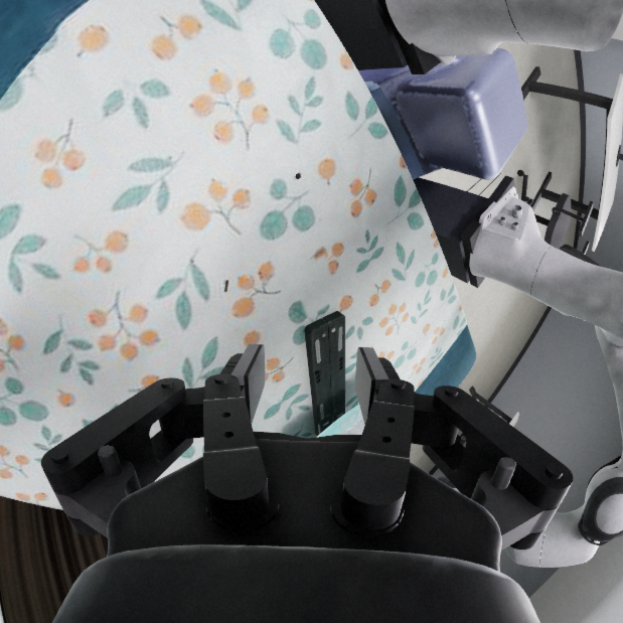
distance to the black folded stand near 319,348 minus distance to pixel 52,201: 26.0cm.
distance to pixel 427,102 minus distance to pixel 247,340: 6.6cm.
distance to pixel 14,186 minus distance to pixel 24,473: -9.7cm.
